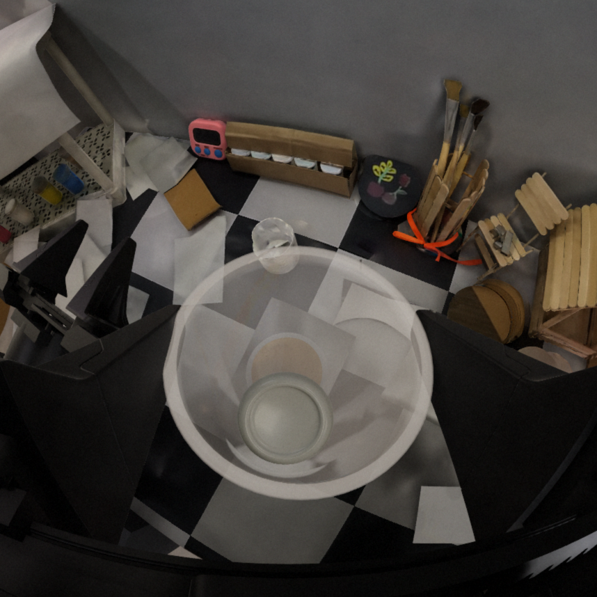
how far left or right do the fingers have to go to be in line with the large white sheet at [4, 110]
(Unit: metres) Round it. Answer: Left 0.30 m
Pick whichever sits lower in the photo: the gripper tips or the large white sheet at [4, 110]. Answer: The gripper tips
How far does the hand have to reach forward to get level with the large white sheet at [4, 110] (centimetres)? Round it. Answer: ~24 cm
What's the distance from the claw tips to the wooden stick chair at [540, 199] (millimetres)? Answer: ~331 mm
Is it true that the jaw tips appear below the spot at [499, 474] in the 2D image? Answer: No
